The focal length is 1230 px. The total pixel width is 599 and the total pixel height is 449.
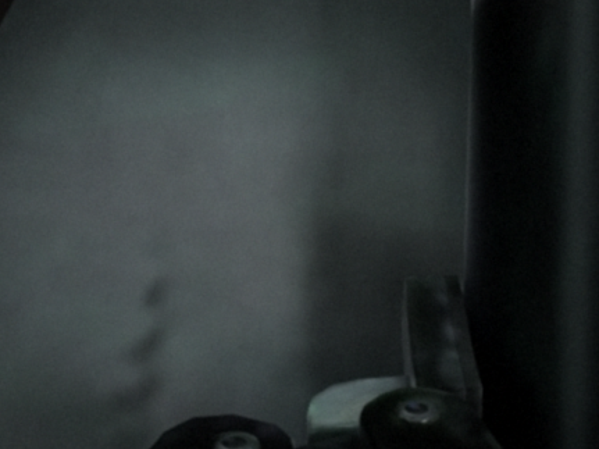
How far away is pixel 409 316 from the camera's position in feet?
0.506

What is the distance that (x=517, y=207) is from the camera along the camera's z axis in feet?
0.484

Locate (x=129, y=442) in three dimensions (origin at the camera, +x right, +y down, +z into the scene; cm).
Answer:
(-2.6, 3.4, 19.1)

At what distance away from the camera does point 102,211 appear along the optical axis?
0.648 feet

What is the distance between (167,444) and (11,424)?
3.03 inches

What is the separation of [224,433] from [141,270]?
0.078 meters

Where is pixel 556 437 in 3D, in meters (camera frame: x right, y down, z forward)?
(0.029, 0.024, 0.138)

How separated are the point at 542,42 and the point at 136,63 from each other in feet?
0.255

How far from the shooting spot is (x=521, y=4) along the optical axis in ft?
0.501

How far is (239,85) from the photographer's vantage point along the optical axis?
0.203 m

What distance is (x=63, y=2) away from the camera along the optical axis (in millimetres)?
204

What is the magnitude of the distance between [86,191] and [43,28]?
28 mm

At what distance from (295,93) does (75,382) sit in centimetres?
5.8

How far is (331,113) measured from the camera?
0.665 ft

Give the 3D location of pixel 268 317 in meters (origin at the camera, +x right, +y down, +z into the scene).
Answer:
(-0.005, 0.015, 0.195)

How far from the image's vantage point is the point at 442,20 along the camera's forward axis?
0.679 feet

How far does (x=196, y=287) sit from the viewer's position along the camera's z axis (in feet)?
0.643
